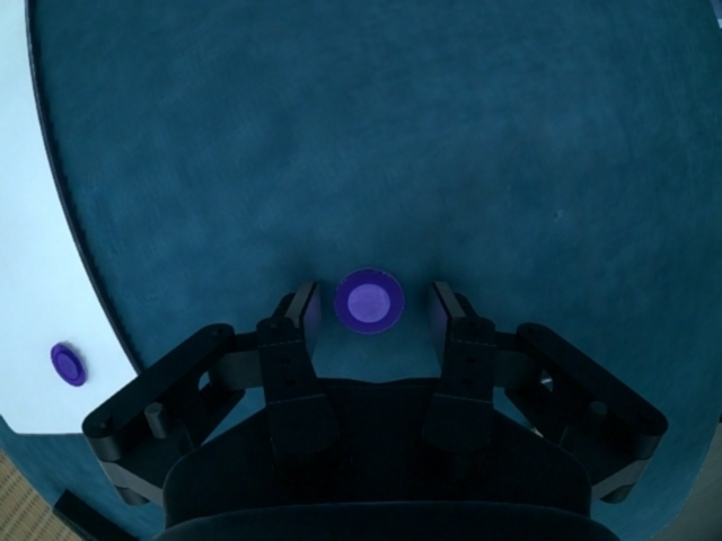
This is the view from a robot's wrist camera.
Measured from the fingertips in the gripper frame, the surface at (598, 239) lies eleven centimetres to the right, three centimetres up and one centimetre forward.
The forward offset of the surface at (588, 254) from the gripper's fingertips along the gripper's pointing direction is one centimetre.
Relative to the gripper, the surface at (501, 409) is on the right.
To center on the surface at (588, 254), the arm must translate right.
